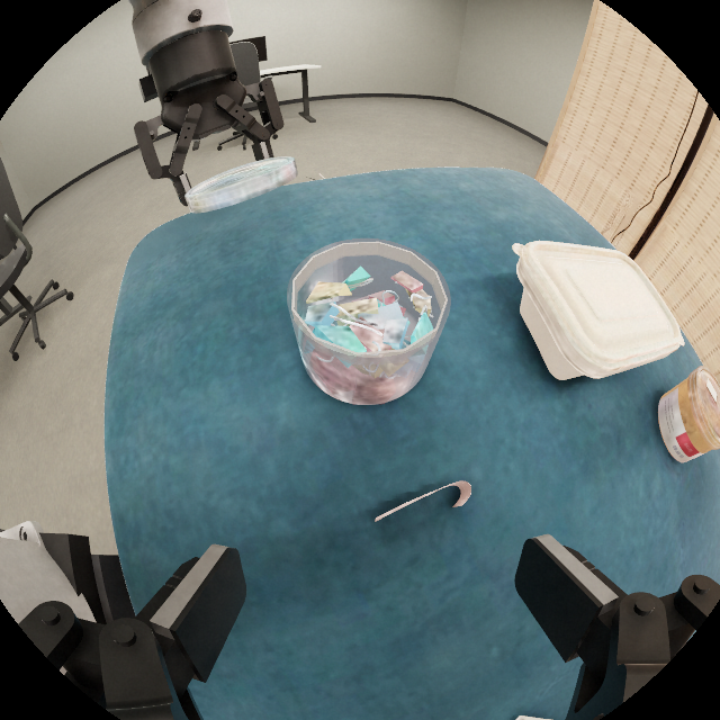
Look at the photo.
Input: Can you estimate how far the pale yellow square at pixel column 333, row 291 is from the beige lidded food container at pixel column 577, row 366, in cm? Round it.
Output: About 17 cm.
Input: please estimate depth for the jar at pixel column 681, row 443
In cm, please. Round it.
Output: About 16 cm.
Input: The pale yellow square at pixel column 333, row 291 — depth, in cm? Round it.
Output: About 18 cm.
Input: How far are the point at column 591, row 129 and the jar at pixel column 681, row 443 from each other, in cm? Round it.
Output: About 98 cm.
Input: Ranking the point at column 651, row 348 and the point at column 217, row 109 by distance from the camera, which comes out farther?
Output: The point at column 217, row 109.
